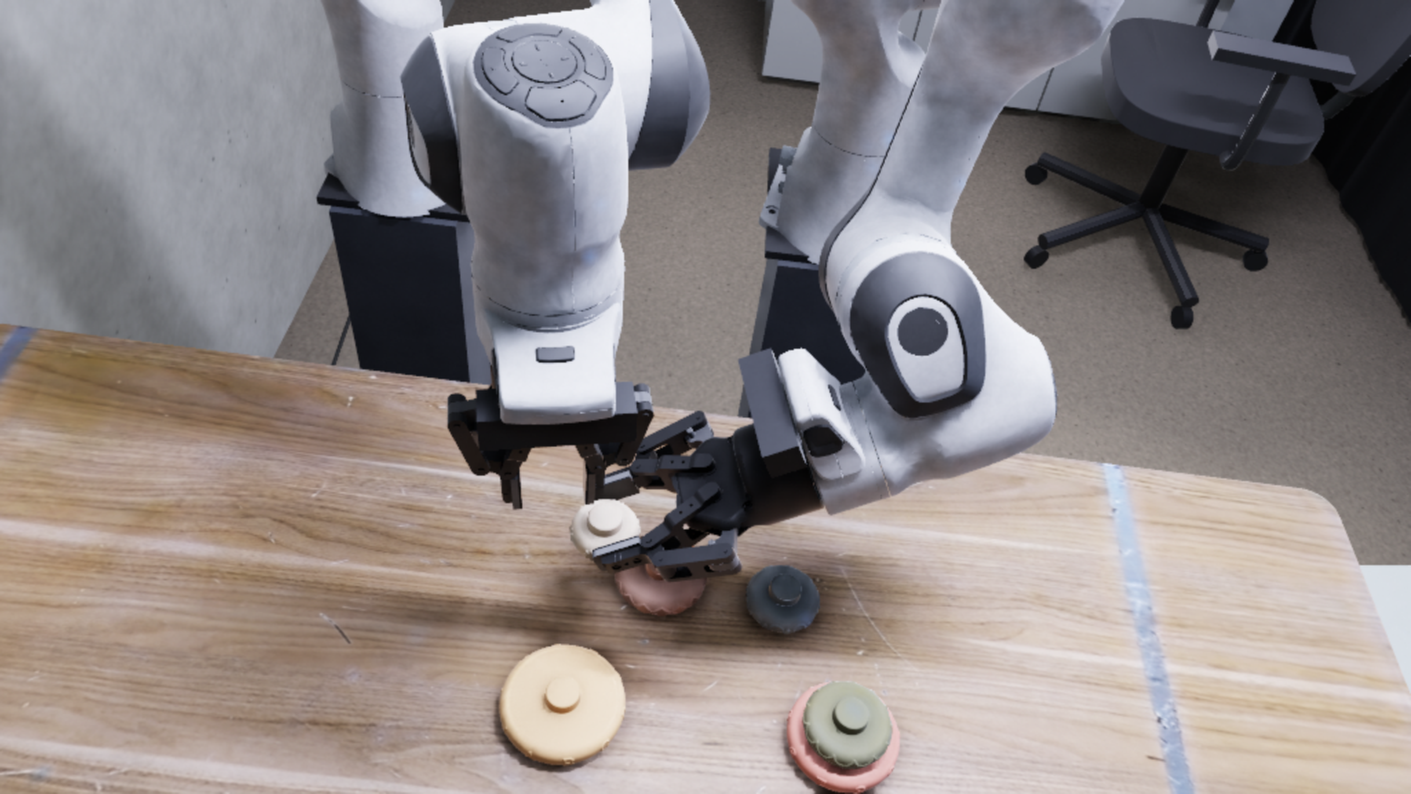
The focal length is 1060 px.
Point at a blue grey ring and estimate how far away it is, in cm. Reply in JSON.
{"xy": [786, 594], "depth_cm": 85.8}
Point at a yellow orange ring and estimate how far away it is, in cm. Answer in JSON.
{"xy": [564, 723], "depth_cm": 77.5}
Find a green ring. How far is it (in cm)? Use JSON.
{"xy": [853, 734], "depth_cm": 77.1}
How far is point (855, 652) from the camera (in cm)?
85.9
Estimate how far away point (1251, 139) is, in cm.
214.5
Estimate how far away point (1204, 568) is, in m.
0.95
